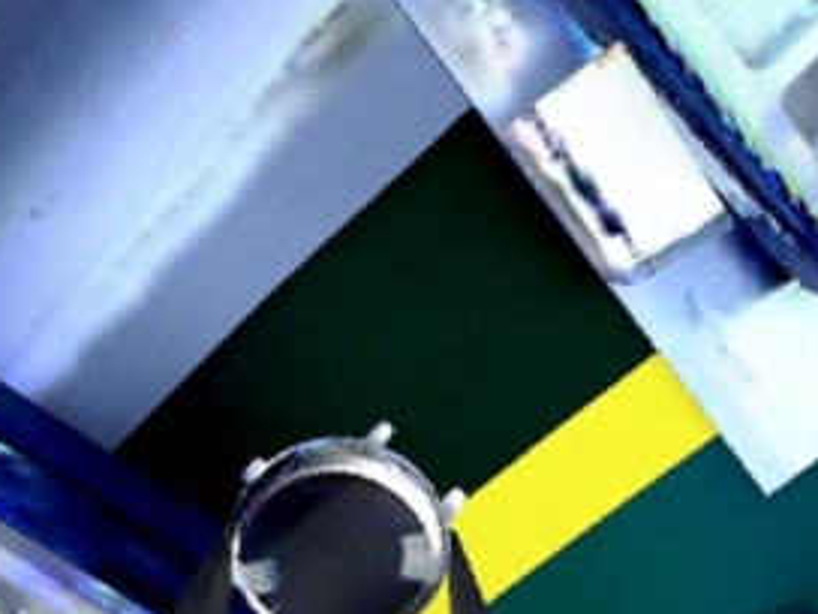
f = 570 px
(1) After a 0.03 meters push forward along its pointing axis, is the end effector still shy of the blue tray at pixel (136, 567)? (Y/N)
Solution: N.
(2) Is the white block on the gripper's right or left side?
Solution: right
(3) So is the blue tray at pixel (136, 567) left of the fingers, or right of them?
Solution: left
